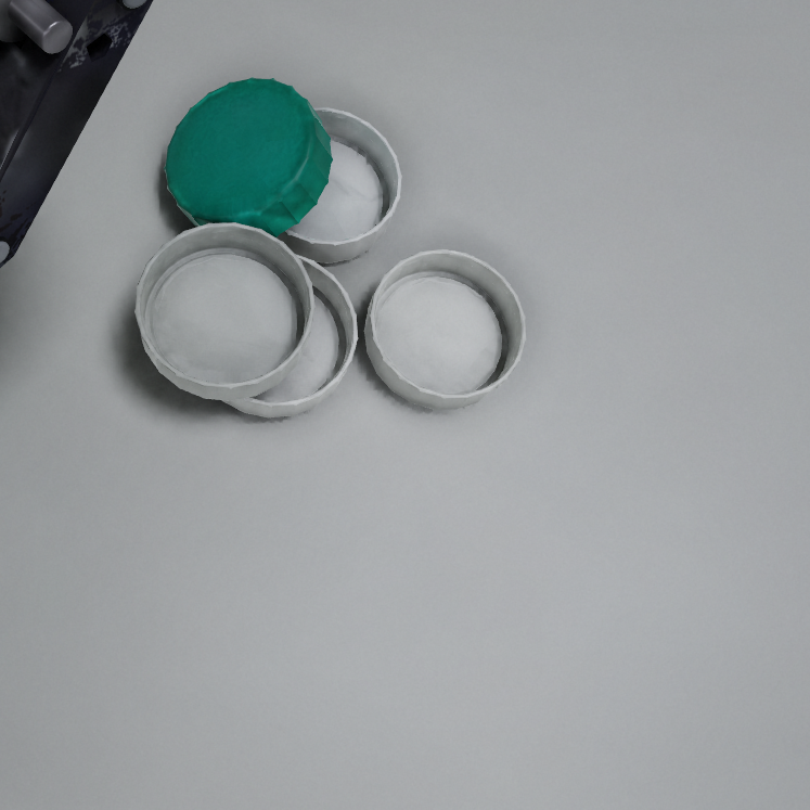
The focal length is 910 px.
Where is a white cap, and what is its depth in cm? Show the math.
Location: (230, 280)
Endpoints: (139, 333), (312, 288)
Apparent span = sqrt((312 - 139)^2 + (333 - 288)^2) = 179 px
Actual span ≈ 4.0 cm
Distance = focal length * actual span / apparent span = 910 * 4.0 / 179 = 20.3 cm
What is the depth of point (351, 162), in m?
0.244
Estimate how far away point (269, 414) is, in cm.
21.7
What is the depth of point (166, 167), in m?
0.225
